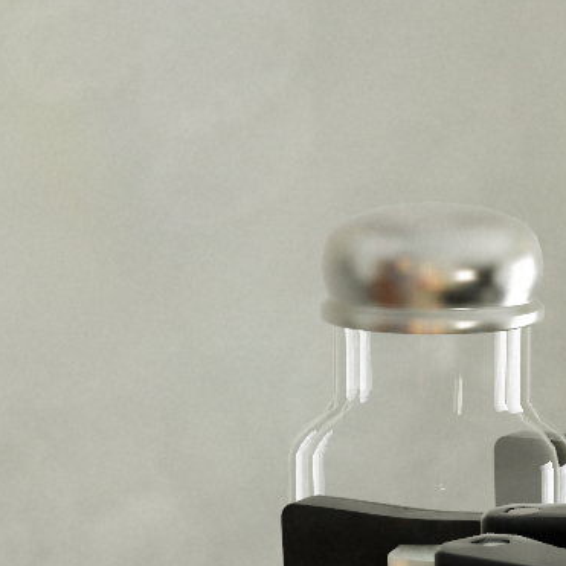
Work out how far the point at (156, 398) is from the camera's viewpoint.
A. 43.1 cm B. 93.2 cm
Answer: A.
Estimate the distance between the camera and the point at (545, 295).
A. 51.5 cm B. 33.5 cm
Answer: A.
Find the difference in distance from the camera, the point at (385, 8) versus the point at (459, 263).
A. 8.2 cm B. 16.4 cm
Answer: B.
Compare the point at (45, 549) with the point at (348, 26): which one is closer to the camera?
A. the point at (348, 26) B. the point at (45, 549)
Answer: B.
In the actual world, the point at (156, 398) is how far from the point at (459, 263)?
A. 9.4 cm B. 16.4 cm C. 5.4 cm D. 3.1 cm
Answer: A.
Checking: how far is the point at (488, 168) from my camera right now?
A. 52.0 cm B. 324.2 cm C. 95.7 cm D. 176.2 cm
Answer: A.
